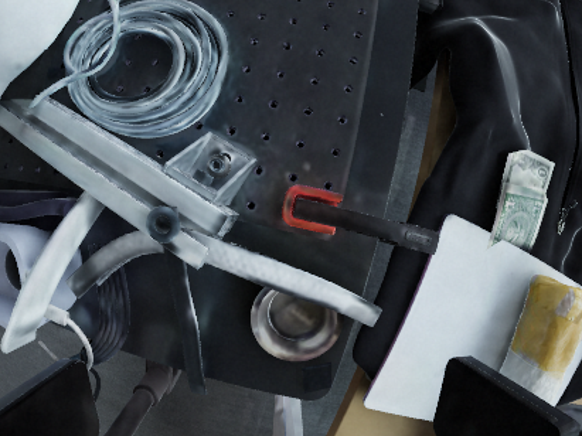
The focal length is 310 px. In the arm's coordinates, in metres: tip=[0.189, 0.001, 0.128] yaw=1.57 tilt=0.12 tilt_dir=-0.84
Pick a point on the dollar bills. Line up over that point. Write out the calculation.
Dollar bills: pixel (521, 191)
Going straight down, the gripper lands at: (281, 281)
Gap right in the image: about 0.224 m
Gap up in the image: about 0.073 m
Image right, in the arm's axes = (cos(yaw), sin(yaw)) = (cos(1.57), sin(1.57)) = (0.001, 1.000)
Image up, in the arm's axes = (-sin(yaw), cos(yaw)) = (-1.000, 0.001)
Move = gap right * image right + gap up * image up = 0.224 * (0.001, 1.000) + 0.073 * (-1.000, 0.001) = (-0.073, 0.224) m
Target = tip + move = (0.189, 0.001) + (-0.073, 0.224) = (0.116, 0.225) m
Distance to move = sqrt((-0.073)^2 + 0.224^2) = 0.236 m
Lined up before the move (within 0.02 m)? 0.236 >= 0.02, so no
